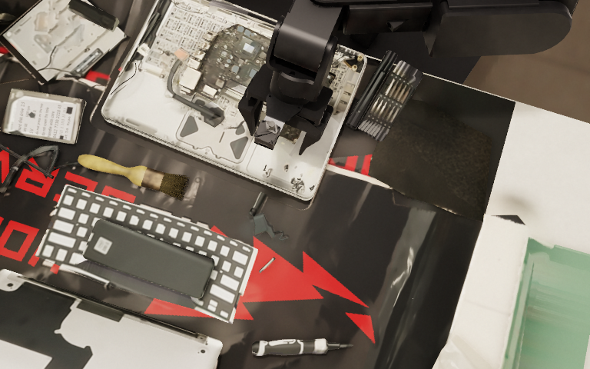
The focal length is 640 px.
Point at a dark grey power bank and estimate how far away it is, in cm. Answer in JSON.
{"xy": [164, 265], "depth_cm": 88.3}
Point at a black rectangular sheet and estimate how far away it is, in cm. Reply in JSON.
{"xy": [449, 167], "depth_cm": 93.1}
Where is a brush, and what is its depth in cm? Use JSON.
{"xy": [138, 174], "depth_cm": 91.4}
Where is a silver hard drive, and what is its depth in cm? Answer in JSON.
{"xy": [23, 105], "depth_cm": 93.2}
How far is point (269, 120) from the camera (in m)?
0.794
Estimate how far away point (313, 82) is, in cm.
78.2
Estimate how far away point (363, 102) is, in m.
0.943
